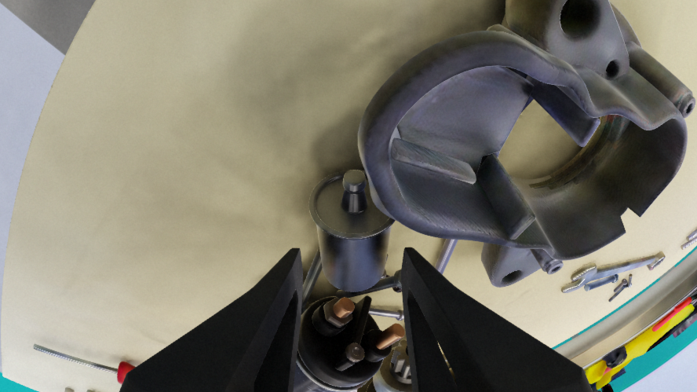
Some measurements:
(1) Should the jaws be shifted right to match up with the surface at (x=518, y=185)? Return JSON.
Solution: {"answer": true}
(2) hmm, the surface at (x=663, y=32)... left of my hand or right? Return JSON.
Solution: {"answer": "right"}
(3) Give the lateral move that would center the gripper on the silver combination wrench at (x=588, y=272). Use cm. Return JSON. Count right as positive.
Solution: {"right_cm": 19.5}
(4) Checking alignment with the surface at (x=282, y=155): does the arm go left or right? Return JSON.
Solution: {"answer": "left"}
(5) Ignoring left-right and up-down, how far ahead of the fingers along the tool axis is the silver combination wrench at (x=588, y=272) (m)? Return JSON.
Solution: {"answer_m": 0.065}
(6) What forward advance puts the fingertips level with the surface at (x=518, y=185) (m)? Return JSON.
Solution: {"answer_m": 0.018}
